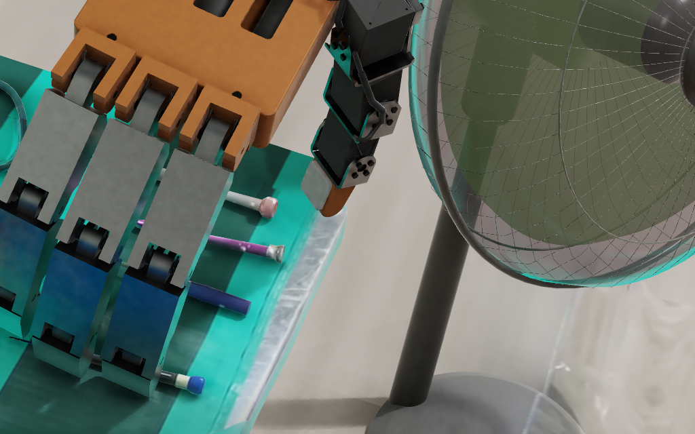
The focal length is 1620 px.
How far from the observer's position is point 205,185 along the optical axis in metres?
0.82

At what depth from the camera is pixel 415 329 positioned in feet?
5.96

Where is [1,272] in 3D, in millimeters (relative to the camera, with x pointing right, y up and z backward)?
(-185, -30, -865)

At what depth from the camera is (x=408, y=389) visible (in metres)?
1.87

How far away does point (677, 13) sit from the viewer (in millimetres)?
1303

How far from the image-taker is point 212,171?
32.38 inches

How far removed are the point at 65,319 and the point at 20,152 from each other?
0.303 ft

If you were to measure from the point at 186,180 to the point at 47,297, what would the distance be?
102 millimetres

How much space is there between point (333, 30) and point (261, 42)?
4.9 cm

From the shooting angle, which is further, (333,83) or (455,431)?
(455,431)

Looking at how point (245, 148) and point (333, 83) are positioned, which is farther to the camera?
point (333, 83)

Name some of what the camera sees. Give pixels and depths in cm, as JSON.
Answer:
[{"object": "soldering iron cord", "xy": [17, 100], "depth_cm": 107.2}, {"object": "purple screwdriver", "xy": [224, 242], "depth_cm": 100.0}, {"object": "blue handled screwdriver", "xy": [220, 298], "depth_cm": 96.2}]

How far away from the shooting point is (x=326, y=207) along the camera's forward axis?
3.219 ft

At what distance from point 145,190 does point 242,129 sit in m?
0.06

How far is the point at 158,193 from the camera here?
2.706ft

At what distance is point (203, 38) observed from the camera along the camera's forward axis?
85.3 cm

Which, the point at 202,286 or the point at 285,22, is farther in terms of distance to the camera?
the point at 202,286

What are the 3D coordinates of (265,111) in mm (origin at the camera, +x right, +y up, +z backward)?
(-43, 55, -838)
